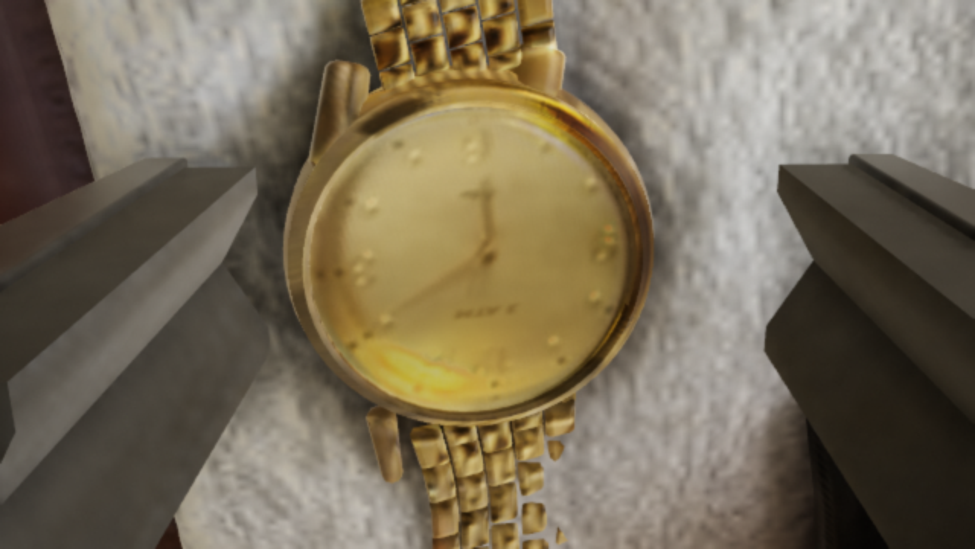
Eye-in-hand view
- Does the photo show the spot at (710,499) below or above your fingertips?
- Below
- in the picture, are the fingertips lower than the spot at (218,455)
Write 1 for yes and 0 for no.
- 0
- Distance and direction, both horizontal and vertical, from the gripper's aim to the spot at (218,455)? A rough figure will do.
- Left by 4 centimeters, then down by 3 centimeters
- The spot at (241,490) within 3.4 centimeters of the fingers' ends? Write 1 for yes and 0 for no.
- 0
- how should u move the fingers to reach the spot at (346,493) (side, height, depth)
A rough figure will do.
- Left by 2 centimeters, then down by 3 centimeters, then forward by 1 centimeter
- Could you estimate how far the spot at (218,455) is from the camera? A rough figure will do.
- 13 centimeters
